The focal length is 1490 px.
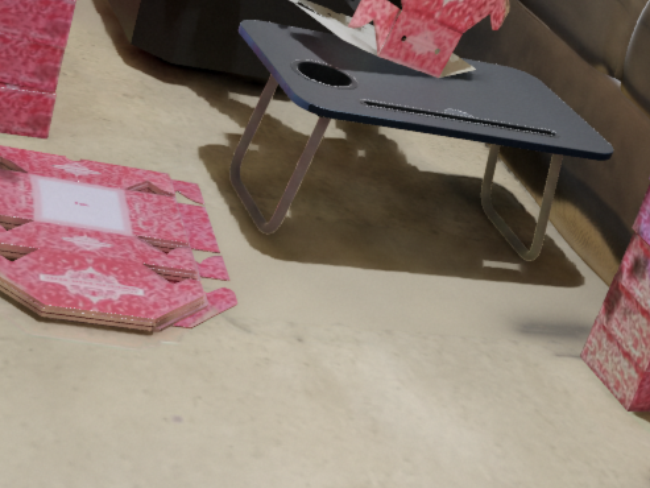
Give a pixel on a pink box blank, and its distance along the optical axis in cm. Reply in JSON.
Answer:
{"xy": [85, 228], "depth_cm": 208.4}

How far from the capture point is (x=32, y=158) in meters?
2.23

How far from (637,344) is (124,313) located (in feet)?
2.38

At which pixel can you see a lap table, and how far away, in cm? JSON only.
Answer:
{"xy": [557, 128], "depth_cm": 234.7}

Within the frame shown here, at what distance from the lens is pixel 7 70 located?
2.29 meters

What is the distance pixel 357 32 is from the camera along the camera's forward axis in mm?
2429

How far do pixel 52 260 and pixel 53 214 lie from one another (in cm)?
13.1

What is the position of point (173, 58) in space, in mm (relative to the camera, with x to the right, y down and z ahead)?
(-267, -327, 2674)

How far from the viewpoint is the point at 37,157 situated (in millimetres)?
2237

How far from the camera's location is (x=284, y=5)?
8.820 feet

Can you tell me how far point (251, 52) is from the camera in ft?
8.90

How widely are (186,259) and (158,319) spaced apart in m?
0.18

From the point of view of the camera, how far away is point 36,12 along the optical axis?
2256 millimetres

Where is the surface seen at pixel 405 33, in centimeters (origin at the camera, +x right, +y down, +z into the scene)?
(12.4, -32.3, 231.0)

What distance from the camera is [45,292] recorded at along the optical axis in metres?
1.91
